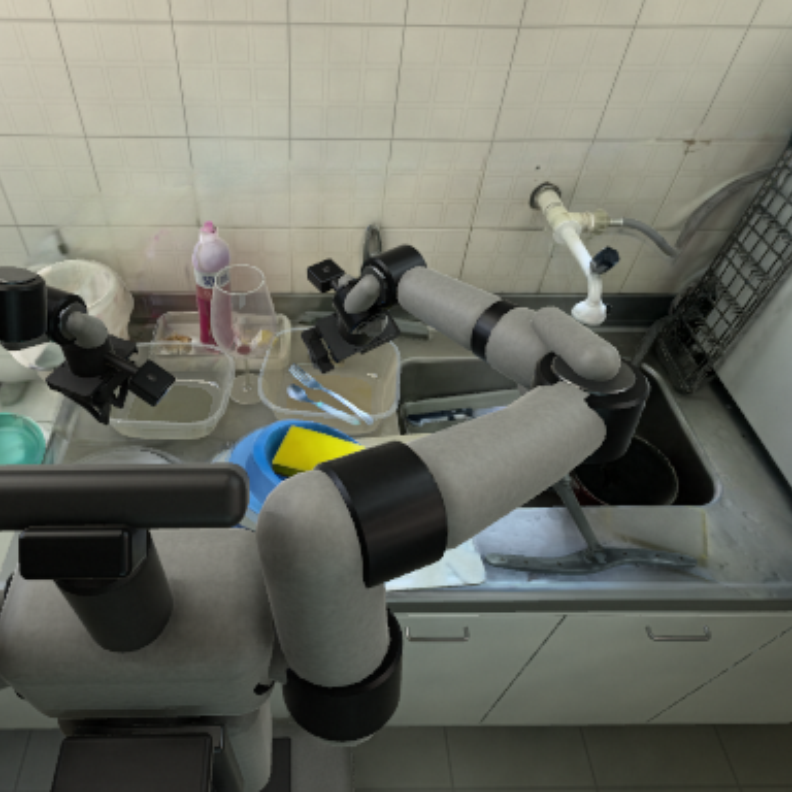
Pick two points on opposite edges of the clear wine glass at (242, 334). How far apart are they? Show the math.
True size ≈ 9.9 cm
Opposite edges: (212, 334), (276, 334)
Size in the image = 276 - 212 = 64 px
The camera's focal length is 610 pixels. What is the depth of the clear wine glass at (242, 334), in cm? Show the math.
Distance = focal length · true size / size in the image = 610 · 9.9 / 64 = 94.4 cm
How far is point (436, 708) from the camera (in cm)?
138.7
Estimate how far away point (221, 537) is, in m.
0.468
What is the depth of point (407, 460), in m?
0.392
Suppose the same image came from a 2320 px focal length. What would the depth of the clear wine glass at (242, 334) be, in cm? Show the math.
Distance = focal length · true size / size in the image = 2320 · 9.9 / 64 = 358.9 cm
